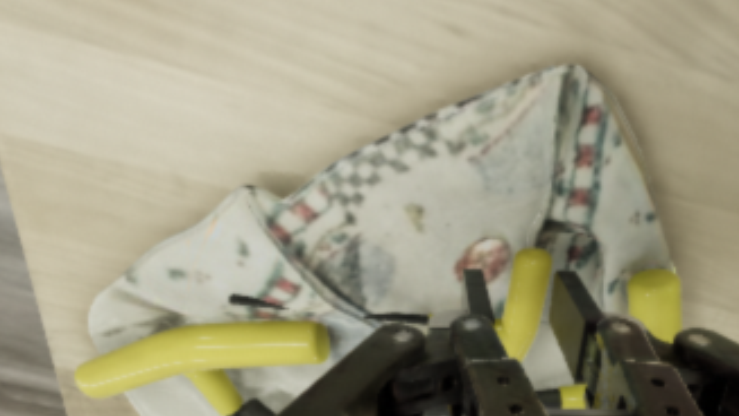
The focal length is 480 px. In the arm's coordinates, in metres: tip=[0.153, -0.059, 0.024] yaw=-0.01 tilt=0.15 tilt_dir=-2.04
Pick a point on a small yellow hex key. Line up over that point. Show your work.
Small yellow hex key: pixel (518, 315)
Going straight down, the gripper lands at: (512, 276)
Gap right in the picture ≈ 0.004 m
Gap up in the picture ≈ -0.017 m
Picture right, in the arm's axes = (cos(yaw), sin(yaw)) = (cos(-0.01), sin(-0.01)) = (1.000, -0.010)
Picture up, in the arm's axes = (-sin(yaw), cos(yaw)) = (0.010, 1.000)
Move = gap right × picture right + gap up × picture up = 0.004 × (1.000, -0.010) + (-0.017) × (0.010, 1.000) = (0.004, -0.017) m
Goal = tip + move = (0.153, -0.059) + (0.004, -0.017) = (0.157, -0.076) m
Length of the move = √(0.004² + (-0.017)²) = 0.017 m
Already lined up (within 0.02 m)? 0.017 < 0.02, so yes
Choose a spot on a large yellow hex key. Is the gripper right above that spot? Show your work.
Large yellow hex key: pixel (157, 360)
Going straight down, the gripper lands at: (512, 276)
Gap right in the picture ≈ -0.152 m
Gap up in the picture ≈ -0.049 m
Picture right, in the arm's axes = (cos(yaw), sin(yaw)) = (cos(-0.01), sin(-0.01)) = (1.000, -0.010)
Picture up, in the arm's axes = (-sin(yaw), cos(yaw)) = (0.010, 1.000)
Move = gap right × picture right + gap up × picture up = -0.152 × (1.000, -0.010) + (-0.049) × (0.010, 1.000) = (-0.152, -0.047) m
Goal = tip + move = (0.153, -0.059) + (-0.152, -0.047) = (0.001, -0.106) m
Length of the move = √((-0.152)² + (-0.047)²) = 0.159 m
Lined up (within 0.02 m)? 0.159 ≥ 0.02, so no
